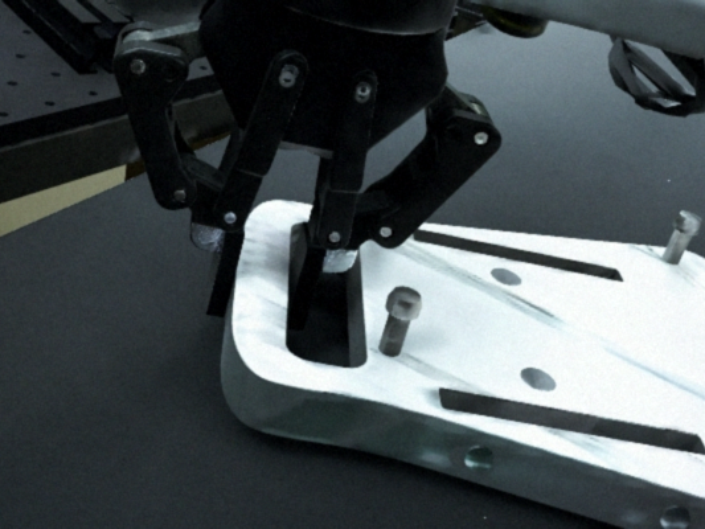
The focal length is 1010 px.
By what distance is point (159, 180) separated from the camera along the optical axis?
34.1 centimetres

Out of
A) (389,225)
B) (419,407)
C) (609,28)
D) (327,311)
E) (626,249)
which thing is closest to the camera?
(609,28)

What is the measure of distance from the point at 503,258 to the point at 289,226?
94 millimetres

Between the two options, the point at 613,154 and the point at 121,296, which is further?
the point at 613,154

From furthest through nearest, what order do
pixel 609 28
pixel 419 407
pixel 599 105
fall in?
pixel 599 105 > pixel 419 407 > pixel 609 28

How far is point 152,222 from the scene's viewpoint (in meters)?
0.455

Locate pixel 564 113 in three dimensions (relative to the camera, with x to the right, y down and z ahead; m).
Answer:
(0.146, -0.105, 0.700)

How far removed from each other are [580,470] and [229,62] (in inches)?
6.84

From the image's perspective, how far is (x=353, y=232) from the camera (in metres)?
0.367

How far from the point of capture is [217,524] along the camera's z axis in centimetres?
30.6

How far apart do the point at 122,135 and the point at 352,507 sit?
312mm

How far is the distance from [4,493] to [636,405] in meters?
0.216

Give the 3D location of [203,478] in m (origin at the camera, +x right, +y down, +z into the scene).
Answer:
(-0.048, 0.068, 0.322)

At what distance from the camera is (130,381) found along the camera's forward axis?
0.356 m

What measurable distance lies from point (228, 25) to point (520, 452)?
166mm

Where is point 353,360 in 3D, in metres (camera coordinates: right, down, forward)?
(0.000, 0.035, 0.371)

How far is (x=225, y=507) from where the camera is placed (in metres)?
0.313

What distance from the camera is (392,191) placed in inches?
14.93

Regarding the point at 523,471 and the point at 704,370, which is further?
the point at 704,370

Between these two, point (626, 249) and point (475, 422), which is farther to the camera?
point (626, 249)

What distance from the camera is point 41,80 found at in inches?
21.67

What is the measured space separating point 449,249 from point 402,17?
0.149m

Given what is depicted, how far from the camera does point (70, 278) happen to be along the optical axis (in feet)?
1.322
